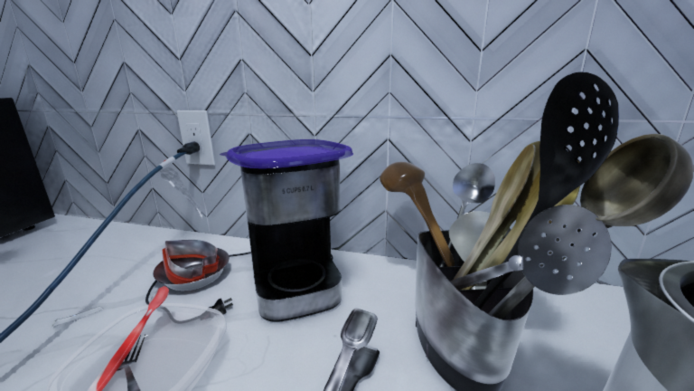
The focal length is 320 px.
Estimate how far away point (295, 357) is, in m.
0.444
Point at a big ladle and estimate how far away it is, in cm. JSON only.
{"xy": [628, 183], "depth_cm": 27.3}
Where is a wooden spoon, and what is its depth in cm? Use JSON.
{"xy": [400, 172], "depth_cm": 53.0}
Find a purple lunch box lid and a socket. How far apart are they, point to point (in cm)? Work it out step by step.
Purple lunch box lid: pixel (323, 147), depth ~ 54.0 cm
Socket: pixel (195, 121), depth ~ 70.7 cm
Offset in the image plane ~ 30.7 cm
Depth offset = 70.7 - 54.0 = 16.7 cm
Total distance = sqrt(offset in the image plane**2 + depth offset**2) = sqrt(30.7**2 + 16.7**2) = 34.9 cm
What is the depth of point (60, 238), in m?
0.795
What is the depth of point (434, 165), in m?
0.605
